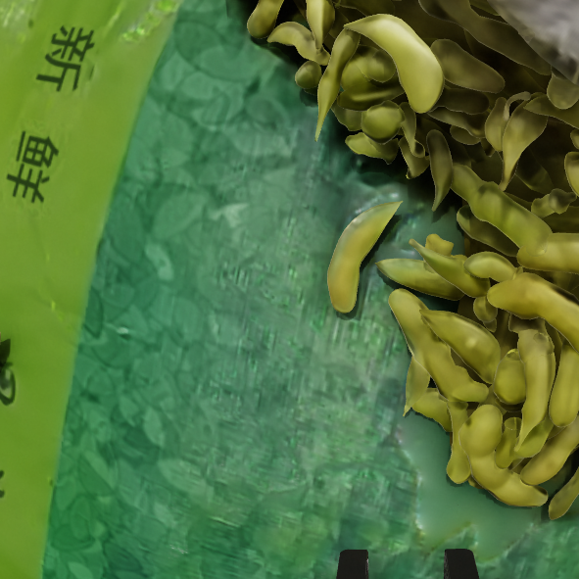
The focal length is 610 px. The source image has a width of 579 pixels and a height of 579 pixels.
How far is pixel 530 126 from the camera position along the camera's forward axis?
6.05 inches

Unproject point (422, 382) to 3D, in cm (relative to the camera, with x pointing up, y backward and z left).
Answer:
(-3.4, -21.5, -4.8)

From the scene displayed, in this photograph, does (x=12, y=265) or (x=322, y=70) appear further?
(x=12, y=265)

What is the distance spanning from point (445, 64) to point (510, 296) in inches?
2.89

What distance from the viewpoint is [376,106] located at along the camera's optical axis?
0.194 meters

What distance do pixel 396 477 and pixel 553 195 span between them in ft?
0.407

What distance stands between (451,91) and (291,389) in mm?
124

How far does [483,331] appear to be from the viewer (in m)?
0.201

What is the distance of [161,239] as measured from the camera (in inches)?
9.30

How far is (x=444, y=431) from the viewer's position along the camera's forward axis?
22.4 centimetres

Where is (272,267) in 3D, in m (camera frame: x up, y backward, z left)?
(0.008, -0.231, 0.006)

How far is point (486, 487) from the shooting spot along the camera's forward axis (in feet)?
0.679

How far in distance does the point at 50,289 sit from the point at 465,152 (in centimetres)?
17.7

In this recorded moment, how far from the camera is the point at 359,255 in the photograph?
0.219 metres

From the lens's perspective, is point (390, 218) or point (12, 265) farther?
point (12, 265)

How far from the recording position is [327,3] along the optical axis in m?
0.190

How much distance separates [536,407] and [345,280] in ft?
0.269

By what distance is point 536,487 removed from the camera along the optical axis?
0.208 m

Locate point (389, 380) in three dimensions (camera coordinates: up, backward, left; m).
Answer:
(-0.035, -0.227, -0.038)
